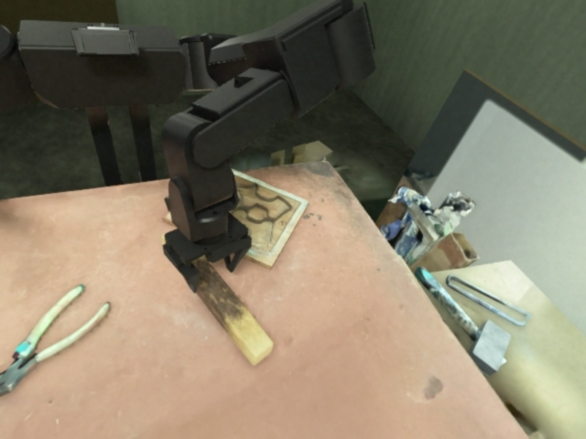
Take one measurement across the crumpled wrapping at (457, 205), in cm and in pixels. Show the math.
Real size ≈ 9.9 cm
Endpoints: (440, 221), (468, 197)
Size in the image = √((468 − 440)² + (221 − 197)²) = 37 px
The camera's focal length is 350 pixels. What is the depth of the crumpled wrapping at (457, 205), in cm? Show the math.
Distance from the camera = focal length × real size ÷ size in the image = 350 × 9.9 ÷ 37 = 93.6 cm
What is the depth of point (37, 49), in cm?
57.4
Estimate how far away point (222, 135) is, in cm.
39.4
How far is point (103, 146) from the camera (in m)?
0.88
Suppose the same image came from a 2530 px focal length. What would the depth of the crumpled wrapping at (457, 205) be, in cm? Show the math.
Distance from the camera = focal length × real size ÷ size in the image = 2530 × 9.9 ÷ 37 = 676.9 cm
